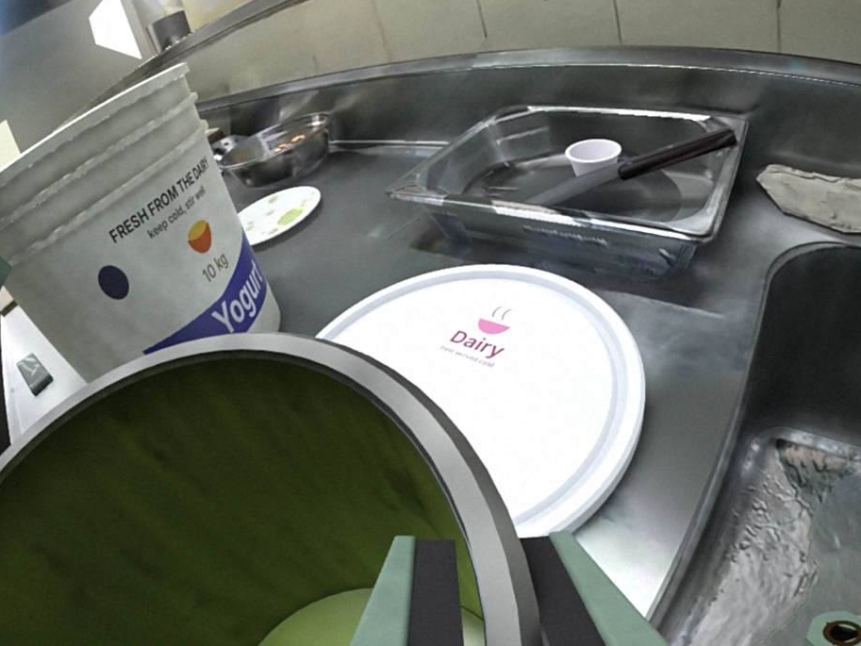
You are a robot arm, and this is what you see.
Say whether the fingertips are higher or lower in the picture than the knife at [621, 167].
The fingertips are lower in the picture.
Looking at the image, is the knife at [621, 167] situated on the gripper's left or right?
From the hand's current position, the knife at [621, 167] is to the right.
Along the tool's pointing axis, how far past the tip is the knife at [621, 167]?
The fingertips would come level with the knife at [621, 167] after a forward move of 35.4 centimetres.
